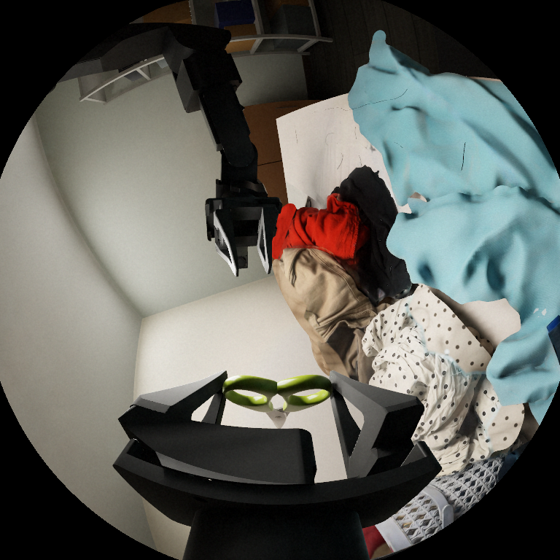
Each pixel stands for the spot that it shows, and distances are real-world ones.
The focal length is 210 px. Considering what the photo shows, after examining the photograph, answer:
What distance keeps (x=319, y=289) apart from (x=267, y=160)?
1222 mm

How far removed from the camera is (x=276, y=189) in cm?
139.4

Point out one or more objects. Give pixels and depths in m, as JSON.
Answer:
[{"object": "green handled scissors", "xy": [268, 391], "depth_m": 0.111}]

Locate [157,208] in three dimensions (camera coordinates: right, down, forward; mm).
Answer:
(-1138, -659, 1588)

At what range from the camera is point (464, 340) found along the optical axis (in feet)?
0.520

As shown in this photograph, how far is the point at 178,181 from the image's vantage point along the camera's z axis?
1512 mm

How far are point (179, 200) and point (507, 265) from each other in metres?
2.017

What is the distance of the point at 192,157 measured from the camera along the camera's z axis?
142.2 cm

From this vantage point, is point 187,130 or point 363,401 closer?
point 363,401

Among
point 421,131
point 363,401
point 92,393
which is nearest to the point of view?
point 363,401

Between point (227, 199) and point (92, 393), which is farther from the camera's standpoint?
point (92, 393)

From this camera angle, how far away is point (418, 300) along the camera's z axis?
0.247m

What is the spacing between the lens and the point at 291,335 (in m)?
1.897

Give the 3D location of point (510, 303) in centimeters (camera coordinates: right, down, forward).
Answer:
(18.9, 1.9, 9.0)

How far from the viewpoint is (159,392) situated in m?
0.070

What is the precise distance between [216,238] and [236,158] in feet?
0.429

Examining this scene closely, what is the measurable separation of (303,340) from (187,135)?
82.06 inches

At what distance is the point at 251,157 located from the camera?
0.897 feet
